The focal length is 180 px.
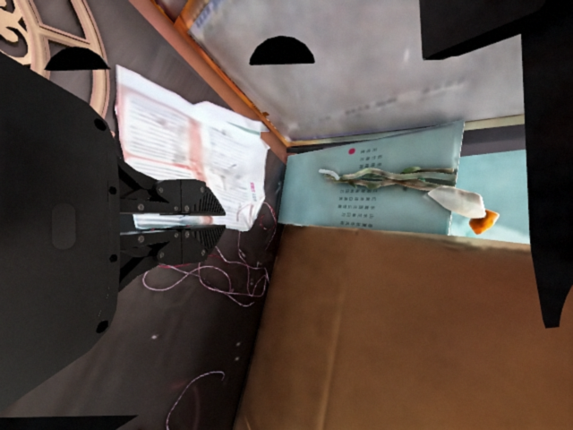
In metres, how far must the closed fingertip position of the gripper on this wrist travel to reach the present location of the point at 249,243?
0.129

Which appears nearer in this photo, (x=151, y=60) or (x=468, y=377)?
(x=468, y=377)

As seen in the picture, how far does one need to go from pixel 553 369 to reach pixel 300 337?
0.227m

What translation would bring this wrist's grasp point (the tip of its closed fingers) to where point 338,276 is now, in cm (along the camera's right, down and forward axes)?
(15.0, 7.4, 3.4)

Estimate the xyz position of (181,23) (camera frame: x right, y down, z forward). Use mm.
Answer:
(-129, -234, 218)

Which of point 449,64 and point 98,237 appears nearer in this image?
point 98,237

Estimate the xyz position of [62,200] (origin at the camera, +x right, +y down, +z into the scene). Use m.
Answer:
(-0.063, -0.004, 0.050)

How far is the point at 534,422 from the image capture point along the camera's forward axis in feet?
0.404

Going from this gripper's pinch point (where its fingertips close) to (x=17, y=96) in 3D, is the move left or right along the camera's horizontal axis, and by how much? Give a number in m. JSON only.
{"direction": "right", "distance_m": 0.017}

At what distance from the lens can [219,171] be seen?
9.60 inches

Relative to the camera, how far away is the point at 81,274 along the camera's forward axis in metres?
0.054

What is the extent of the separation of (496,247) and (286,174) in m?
0.305

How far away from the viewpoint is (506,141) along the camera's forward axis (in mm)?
253

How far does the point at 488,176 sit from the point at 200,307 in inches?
17.26

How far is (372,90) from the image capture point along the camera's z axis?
215 mm

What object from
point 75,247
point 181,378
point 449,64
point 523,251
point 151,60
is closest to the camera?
point 75,247

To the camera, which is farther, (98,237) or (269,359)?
(269,359)

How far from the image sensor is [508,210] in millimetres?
224

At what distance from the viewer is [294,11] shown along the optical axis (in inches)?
6.59

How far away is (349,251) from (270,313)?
0.209m

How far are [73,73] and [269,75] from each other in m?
0.198

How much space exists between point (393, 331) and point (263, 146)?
30.3 centimetres

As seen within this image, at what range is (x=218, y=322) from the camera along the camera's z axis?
0.933ft

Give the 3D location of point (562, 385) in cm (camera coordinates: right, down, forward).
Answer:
(18.5, 11.4, 11.9)

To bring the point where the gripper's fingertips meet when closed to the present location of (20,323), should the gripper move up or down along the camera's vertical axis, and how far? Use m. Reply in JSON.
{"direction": "down", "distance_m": 0.020}

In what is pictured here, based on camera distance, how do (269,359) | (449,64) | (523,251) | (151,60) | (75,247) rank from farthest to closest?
(269,359) → (151,60) → (449,64) → (523,251) → (75,247)

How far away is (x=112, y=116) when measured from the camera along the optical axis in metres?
0.171
